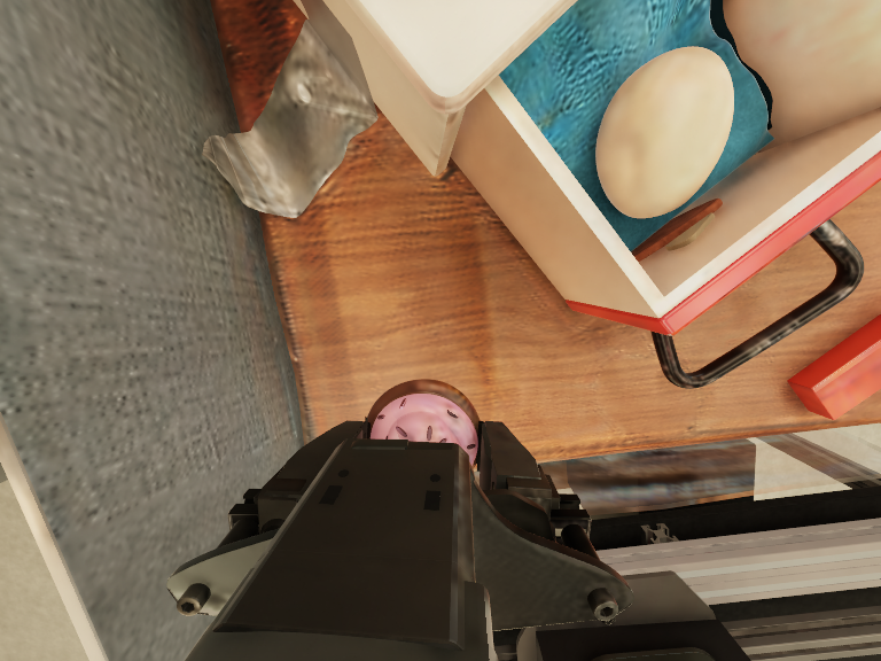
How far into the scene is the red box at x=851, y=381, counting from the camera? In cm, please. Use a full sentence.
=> The distance from the camera to the red box at x=851, y=381 is 18.8 cm.
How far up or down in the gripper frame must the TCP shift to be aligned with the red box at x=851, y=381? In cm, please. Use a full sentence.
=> In the gripper's frame, the red box at x=851, y=381 sits relative to its pointing line, up or down, at 0.7 cm up.
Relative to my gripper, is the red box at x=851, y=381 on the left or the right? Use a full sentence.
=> The lateral correction needed for the red box at x=851, y=381 is to the right.
